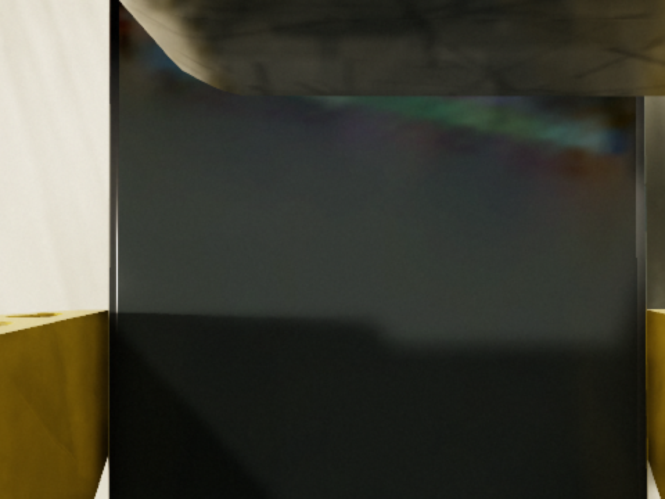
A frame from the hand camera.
The distance between the camera and the spot at pixel (529, 355) comes out to 0.114 metres.
The distance between the camera and the spot at pixel (351, 162) comes out to 0.116 metres.
The distance between the camera and the spot at pixel (363, 392) comes out to 0.115 metres.
The distance between the camera and the spot at pixel (398, 115) comes out to 0.115 metres.
